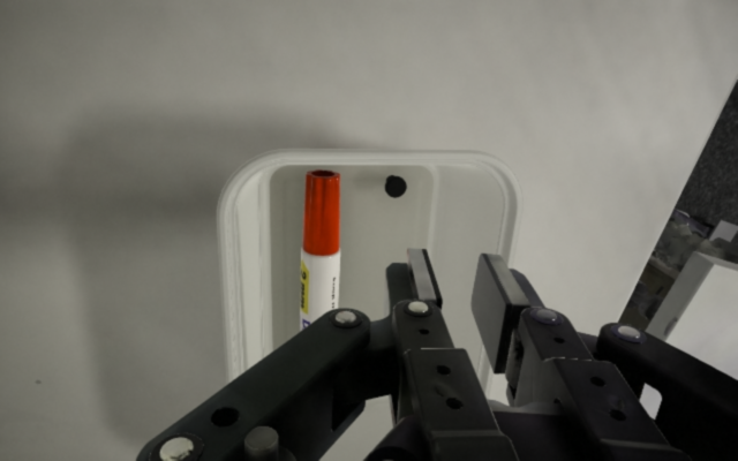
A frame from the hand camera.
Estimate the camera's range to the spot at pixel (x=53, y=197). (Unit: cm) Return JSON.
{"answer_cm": 20.6}
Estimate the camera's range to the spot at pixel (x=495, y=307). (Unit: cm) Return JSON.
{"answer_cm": 13.8}
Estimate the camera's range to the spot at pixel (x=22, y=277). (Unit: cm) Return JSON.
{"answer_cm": 21.5}
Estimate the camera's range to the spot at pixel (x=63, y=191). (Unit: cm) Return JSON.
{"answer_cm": 20.6}
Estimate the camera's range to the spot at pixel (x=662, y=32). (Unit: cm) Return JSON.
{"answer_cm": 23.4}
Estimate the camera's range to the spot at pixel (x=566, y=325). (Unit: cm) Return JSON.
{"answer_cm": 11.7}
